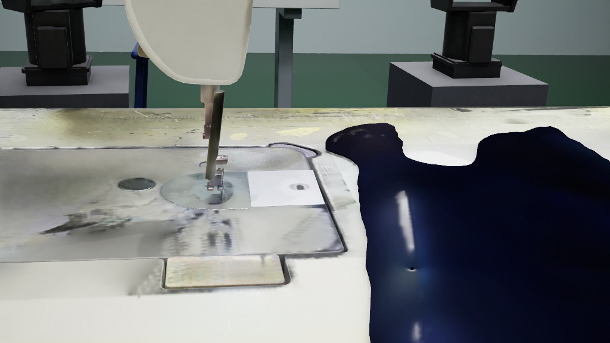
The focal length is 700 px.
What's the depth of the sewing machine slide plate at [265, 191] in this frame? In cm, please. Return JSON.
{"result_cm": 44}
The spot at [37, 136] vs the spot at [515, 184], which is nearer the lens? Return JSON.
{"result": "spot at [515, 184]"}
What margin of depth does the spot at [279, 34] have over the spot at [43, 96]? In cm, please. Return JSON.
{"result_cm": 122}
